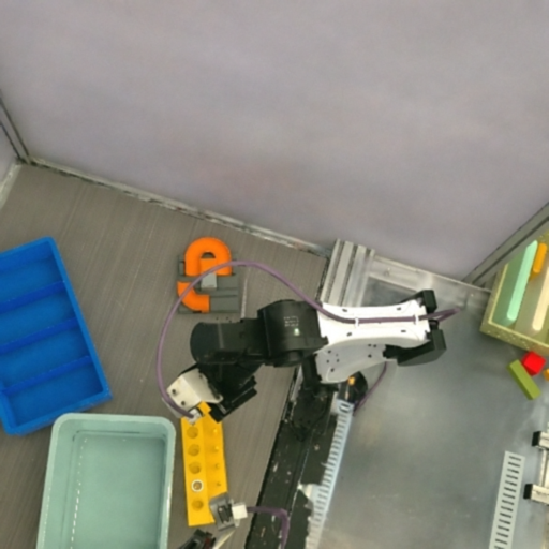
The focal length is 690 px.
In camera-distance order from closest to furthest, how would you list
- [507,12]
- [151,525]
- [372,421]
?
[507,12]
[151,525]
[372,421]

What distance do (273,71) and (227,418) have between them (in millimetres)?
696

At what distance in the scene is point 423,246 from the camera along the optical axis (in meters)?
1.449

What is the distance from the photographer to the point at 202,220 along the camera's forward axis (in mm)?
1521

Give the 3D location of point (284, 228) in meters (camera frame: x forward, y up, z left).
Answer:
(1.569, 0.103, -0.023)

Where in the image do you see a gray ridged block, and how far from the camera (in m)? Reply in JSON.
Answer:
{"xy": [214, 284], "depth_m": 1.445}

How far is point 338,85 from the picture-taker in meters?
1.024

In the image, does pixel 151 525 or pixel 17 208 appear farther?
pixel 17 208

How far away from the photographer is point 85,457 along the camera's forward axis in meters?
1.339

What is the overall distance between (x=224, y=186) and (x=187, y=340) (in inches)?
12.99

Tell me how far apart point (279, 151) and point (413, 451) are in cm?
65.5

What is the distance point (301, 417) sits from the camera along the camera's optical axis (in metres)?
1.381

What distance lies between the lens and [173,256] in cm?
148.8

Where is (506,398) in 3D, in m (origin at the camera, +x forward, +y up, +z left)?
(1.449, -0.258, -0.484)

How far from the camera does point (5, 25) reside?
1123mm

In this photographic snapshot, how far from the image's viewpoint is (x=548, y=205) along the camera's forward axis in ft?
3.792

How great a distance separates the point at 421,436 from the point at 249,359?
0.582 meters

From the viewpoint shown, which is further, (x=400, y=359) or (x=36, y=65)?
(x=36, y=65)
